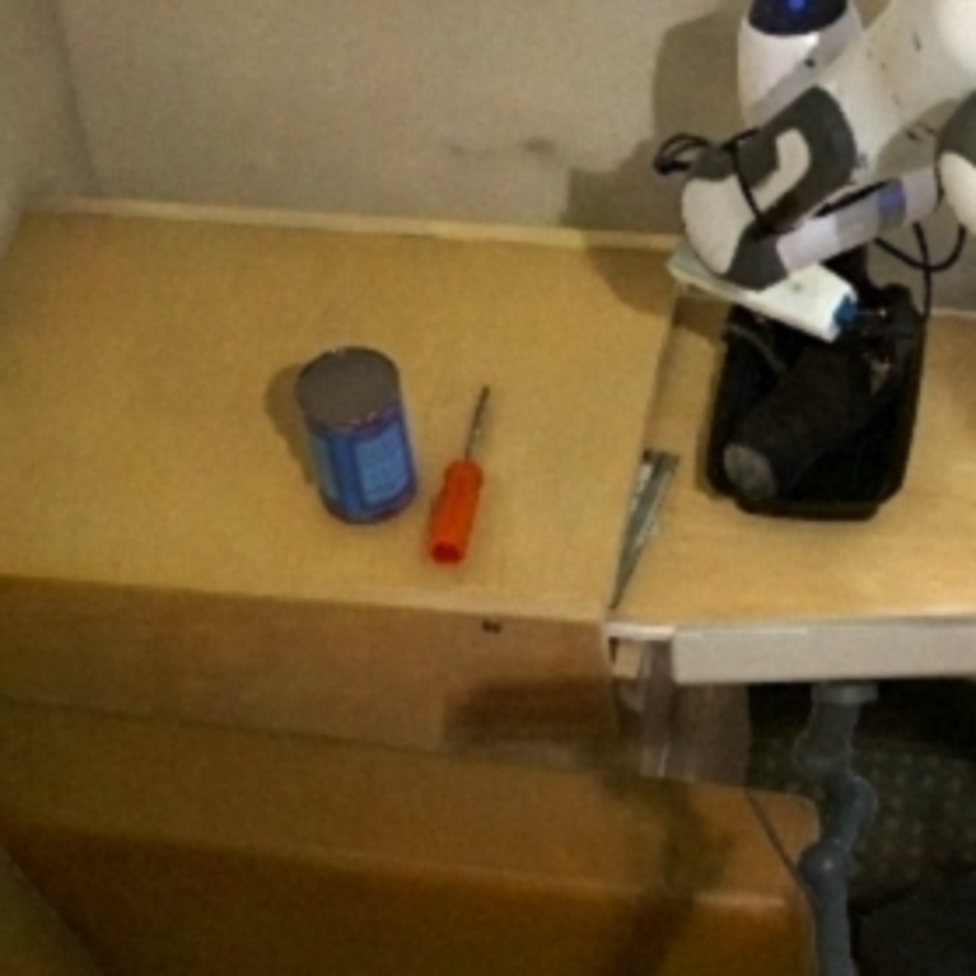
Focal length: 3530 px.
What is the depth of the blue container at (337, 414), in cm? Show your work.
Actual span ≈ 13.5 cm
Edges: (339, 346), (374, 524)
Span in the image = √((374 − 339)² + (524 − 346)²) = 181 px
Depth = focal length × actual span ÷ span in the image = 3530 × 13.5 ÷ 181 = 263.3 cm
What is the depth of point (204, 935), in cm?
256.2
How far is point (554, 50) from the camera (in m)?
2.784
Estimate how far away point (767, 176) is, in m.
2.231
